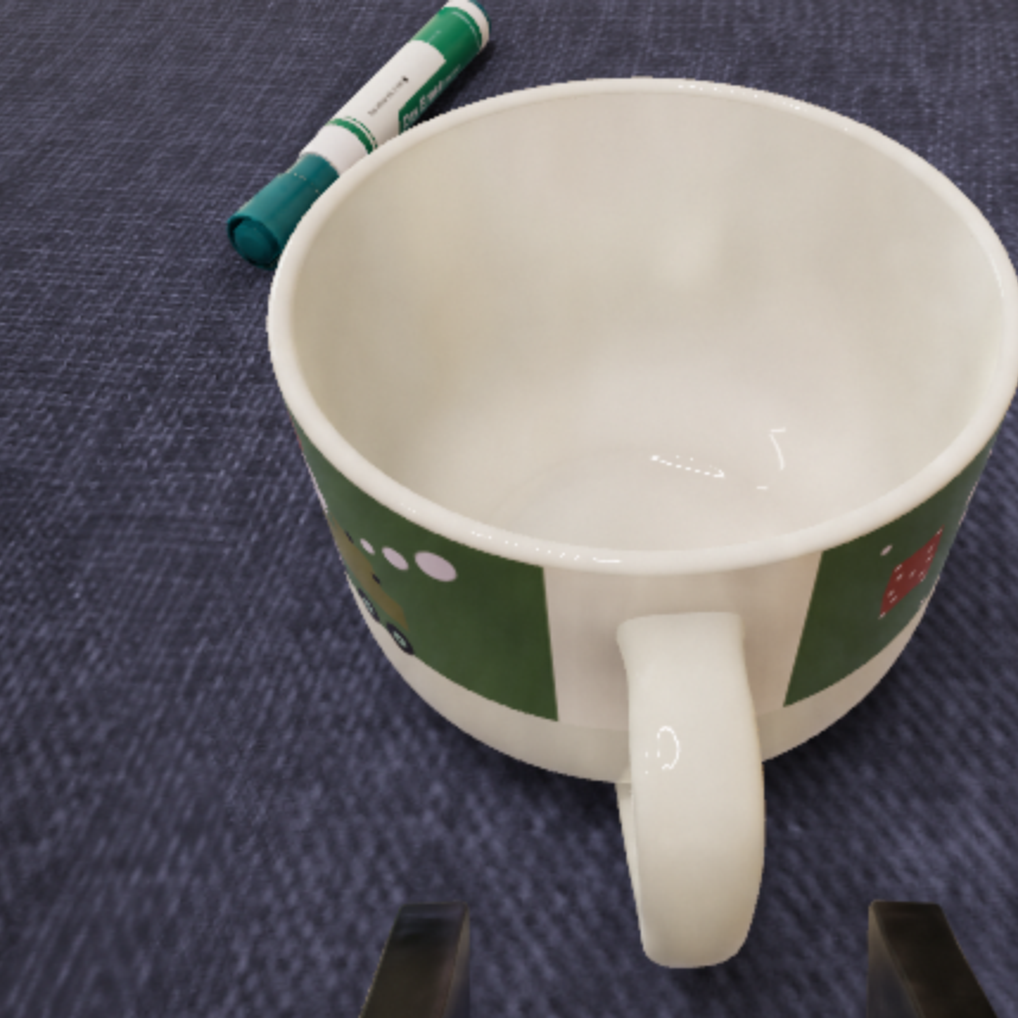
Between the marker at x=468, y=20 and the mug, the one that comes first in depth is the mug.
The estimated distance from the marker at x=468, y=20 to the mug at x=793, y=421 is 20.9 cm.
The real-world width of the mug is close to 11.7 cm.
